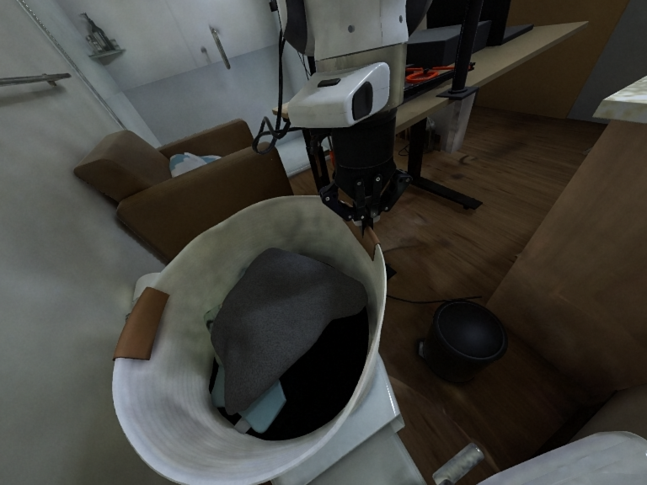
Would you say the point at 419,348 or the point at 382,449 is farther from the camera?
The point at 419,348.

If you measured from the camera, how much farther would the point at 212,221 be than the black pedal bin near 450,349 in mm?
407 millimetres.

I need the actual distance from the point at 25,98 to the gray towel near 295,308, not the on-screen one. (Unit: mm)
1291 millimetres.

